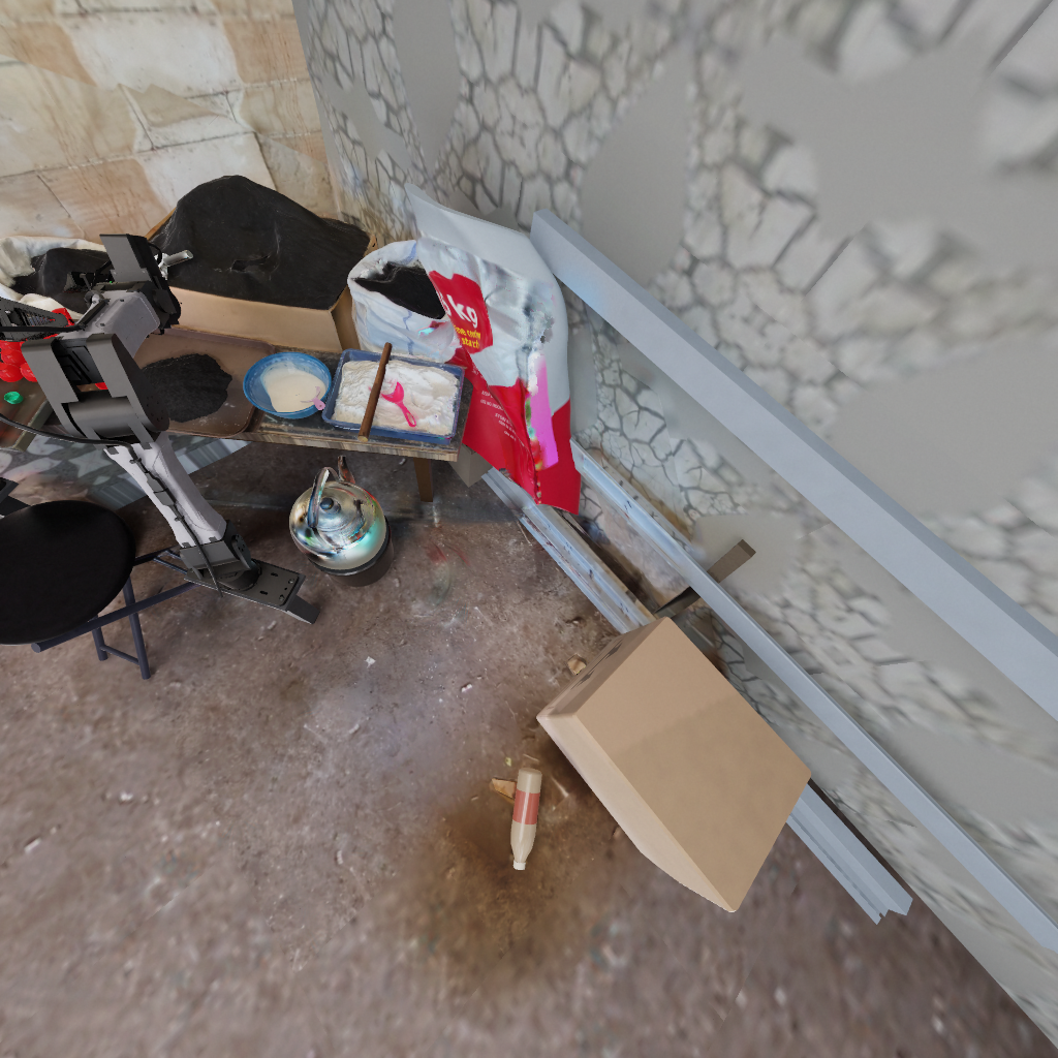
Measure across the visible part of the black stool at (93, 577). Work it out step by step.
True span ~ 26.3 cm
Edges: (80, 635), (110, 510)
Apparent span = sqrt((110 - 80)**2 + (635 - 510)**2) = 129 px
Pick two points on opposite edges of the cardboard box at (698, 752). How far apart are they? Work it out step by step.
True span ~ 41.9 cm
Edges: (620, 825), (749, 705)
Apparent span = sqrt((749 - 620)**2 + (825 - 705)**2) = 176 px
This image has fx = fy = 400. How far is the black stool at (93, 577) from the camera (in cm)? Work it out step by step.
Depth = focal length * true span / apparent span = 400 * 26.3 / 129 = 81.6 cm
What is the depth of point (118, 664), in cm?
107.6
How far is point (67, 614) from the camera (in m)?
0.774
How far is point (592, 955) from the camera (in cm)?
94.5
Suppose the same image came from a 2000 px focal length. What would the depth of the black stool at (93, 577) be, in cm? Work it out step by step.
Depth = focal length * true span / apparent span = 2000 * 26.3 / 129 = 407.8 cm
